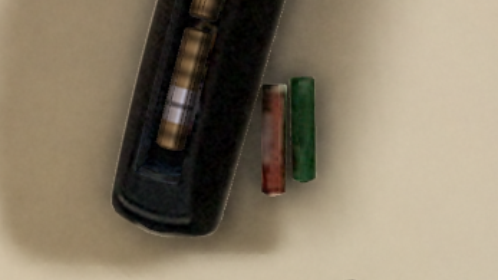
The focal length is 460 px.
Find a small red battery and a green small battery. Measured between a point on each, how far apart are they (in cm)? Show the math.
Small red battery: pixel (270, 165), depth ≈ 18.4 cm
Green small battery: pixel (302, 122), depth ≈ 18.2 cm
Difference in the image plane ≈ 2.1 cm
Depth difference = 18.4 − 18.2 = 0.2 cm
Total distance = √(difference in the image plane² + depth difference²) = √(2.1² + 0.2²) = 2.1 cm
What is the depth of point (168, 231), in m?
0.18
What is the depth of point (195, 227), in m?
0.18
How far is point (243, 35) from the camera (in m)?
0.17
